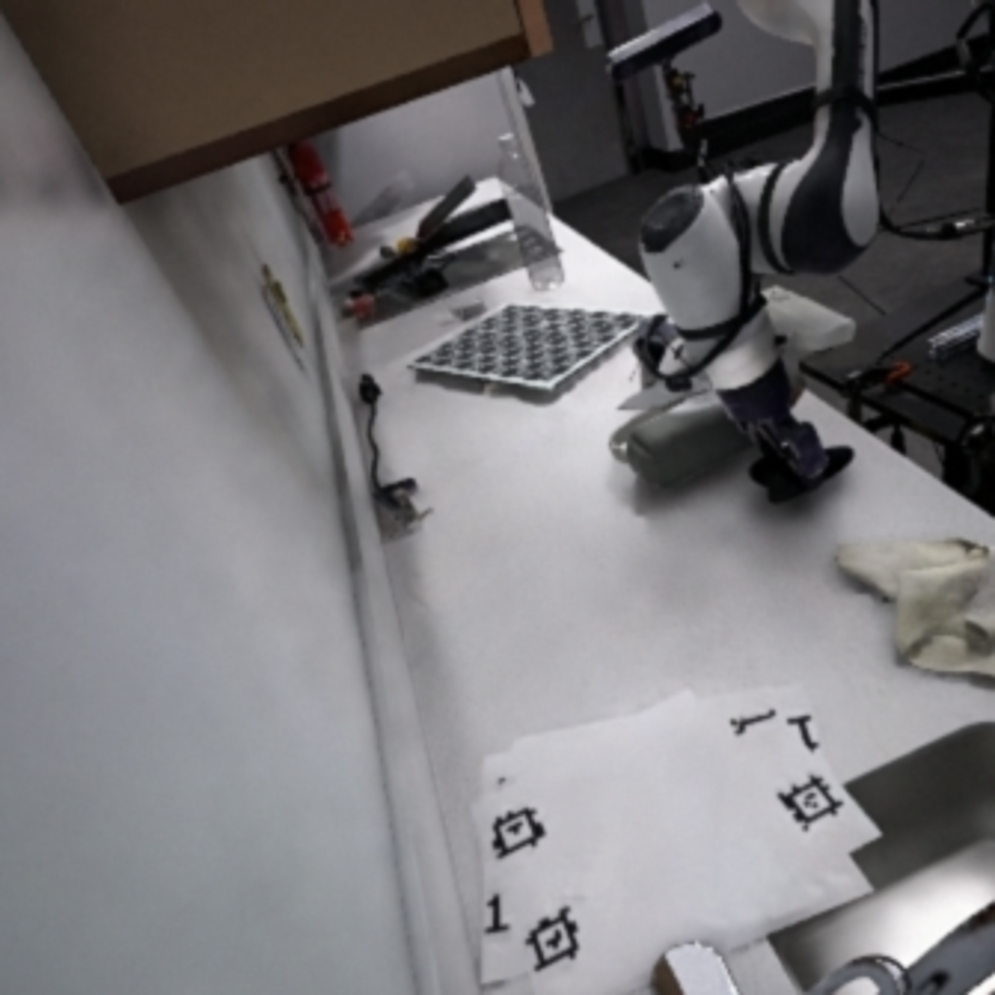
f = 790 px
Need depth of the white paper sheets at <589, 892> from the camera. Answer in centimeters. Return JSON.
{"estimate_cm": 61.7}

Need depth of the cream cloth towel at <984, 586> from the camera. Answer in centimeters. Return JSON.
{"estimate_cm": 70.0}

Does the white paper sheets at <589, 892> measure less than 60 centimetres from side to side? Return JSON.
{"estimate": true}

